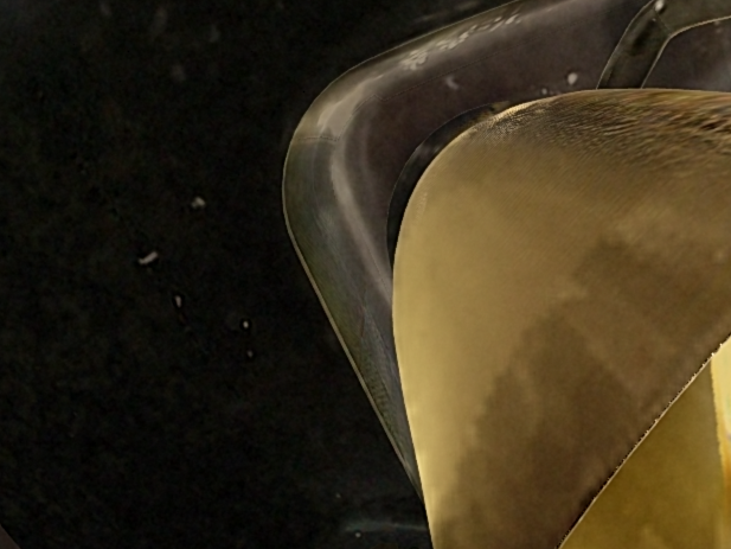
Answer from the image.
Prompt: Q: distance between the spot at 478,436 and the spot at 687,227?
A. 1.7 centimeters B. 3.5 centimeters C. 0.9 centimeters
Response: B. 3.5 centimeters

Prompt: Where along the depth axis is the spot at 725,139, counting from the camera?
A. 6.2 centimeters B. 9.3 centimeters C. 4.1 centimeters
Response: A. 6.2 centimeters

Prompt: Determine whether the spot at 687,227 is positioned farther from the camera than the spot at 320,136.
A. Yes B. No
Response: B. No

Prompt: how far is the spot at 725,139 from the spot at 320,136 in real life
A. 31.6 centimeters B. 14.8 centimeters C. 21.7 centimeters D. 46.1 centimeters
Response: C. 21.7 centimeters

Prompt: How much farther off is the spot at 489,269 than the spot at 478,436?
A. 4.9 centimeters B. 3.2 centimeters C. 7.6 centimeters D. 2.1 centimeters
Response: D. 2.1 centimeters

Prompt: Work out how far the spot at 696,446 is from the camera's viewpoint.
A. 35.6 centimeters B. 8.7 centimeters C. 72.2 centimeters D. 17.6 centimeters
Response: D. 17.6 centimeters

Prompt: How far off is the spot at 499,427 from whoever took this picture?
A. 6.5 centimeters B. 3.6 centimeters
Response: A. 6.5 centimeters

